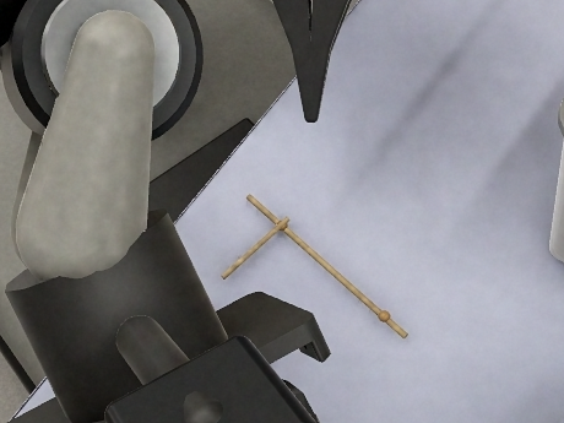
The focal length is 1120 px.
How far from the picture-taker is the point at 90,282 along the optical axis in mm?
324

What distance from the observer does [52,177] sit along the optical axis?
0.32 m

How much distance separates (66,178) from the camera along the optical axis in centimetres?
31.4

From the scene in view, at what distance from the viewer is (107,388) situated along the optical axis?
330 mm

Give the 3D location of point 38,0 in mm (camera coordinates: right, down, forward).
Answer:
(-71, -61, 317)

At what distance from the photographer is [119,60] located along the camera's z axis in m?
0.31

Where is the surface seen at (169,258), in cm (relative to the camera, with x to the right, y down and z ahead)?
(-3.4, 1.4, 33.7)

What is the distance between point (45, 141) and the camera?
319mm

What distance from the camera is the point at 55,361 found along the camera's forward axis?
13.16 inches

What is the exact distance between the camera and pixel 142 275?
1.079 feet

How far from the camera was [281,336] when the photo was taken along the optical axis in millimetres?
337
